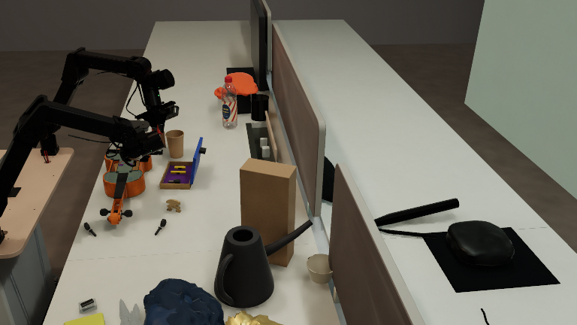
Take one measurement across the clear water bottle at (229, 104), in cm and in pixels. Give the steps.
True span ≈ 20.2 cm
Edges: (229, 82), (229, 129)
Apparent span = 129 - 82 = 47 px
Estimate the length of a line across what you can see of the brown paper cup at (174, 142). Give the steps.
True span ≈ 11.1 cm
Edges: (174, 130), (174, 158)
Apparent span = 158 - 130 = 28 px
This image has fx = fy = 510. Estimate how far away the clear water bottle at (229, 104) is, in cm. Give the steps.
Distance from the camera = focal length · true span / apparent span = 510 · 20.2 / 47 = 219.2 cm
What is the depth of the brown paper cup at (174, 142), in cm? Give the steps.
Distance from the camera = focal length · true span / apparent span = 510 · 11.1 / 28 = 202.2 cm
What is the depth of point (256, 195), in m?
1.335
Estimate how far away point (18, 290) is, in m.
1.811
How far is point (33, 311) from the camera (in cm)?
194.9
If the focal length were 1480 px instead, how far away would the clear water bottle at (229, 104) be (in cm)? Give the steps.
Distance from the camera = focal length · true span / apparent span = 1480 · 20.2 / 47 = 636.1 cm
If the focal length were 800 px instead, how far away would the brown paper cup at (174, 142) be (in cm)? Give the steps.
Distance from the camera = focal length · true span / apparent span = 800 · 11.1 / 28 = 317.1 cm
